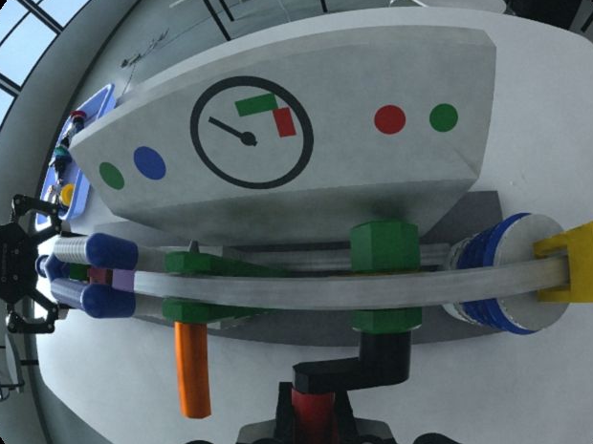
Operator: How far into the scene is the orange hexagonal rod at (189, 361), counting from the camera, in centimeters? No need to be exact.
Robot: 8
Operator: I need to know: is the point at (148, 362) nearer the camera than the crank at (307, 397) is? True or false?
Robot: False
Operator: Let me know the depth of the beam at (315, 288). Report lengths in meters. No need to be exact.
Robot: 0.07
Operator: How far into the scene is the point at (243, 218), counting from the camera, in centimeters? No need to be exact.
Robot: 12
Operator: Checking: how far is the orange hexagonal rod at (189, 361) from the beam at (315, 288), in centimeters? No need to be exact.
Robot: 6
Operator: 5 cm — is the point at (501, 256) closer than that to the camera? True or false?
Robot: False
